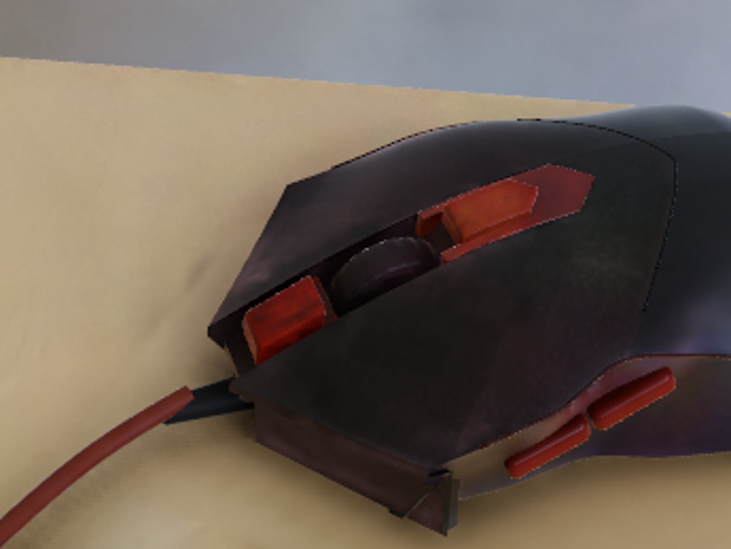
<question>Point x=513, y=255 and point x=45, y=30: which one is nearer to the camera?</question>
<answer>point x=513, y=255</answer>
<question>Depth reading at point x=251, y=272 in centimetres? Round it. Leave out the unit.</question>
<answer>31</answer>
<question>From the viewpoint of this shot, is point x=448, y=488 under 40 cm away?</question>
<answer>yes</answer>
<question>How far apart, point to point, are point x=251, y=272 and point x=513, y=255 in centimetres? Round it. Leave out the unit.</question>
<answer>5</answer>
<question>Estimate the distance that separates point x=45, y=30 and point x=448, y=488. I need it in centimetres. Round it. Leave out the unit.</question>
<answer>53</answer>
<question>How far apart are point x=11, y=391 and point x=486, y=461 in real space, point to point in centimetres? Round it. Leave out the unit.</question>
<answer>8</answer>
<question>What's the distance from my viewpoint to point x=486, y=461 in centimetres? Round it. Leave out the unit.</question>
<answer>29</answer>
